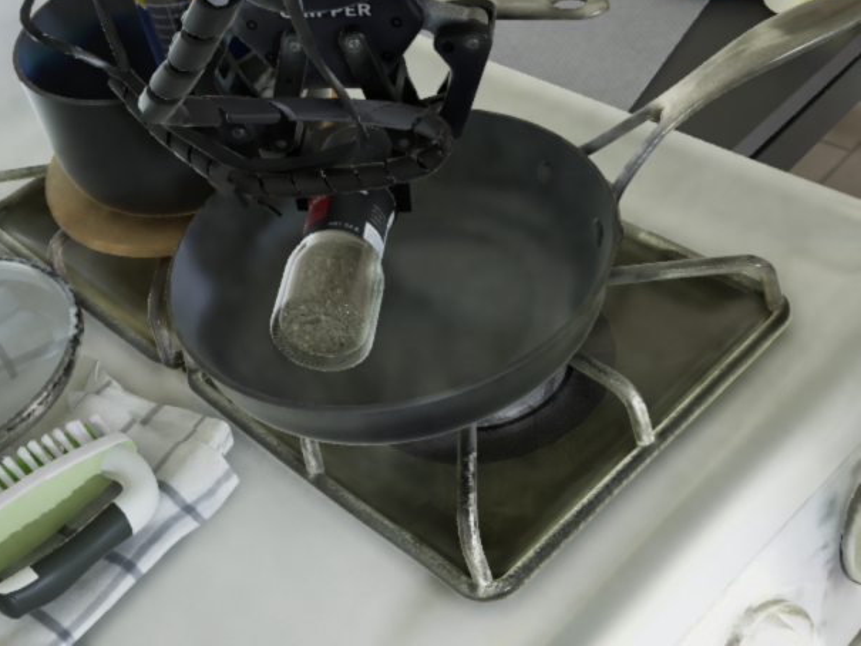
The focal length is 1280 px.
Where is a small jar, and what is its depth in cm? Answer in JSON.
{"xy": [309, 303], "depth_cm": 51.7}
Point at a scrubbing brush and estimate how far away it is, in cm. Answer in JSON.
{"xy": [37, 508], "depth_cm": 57.1}
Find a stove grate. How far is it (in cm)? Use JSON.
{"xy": [706, 394], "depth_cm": 56.7}
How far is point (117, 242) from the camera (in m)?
0.688
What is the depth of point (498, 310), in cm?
58.9
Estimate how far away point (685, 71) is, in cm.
104.8
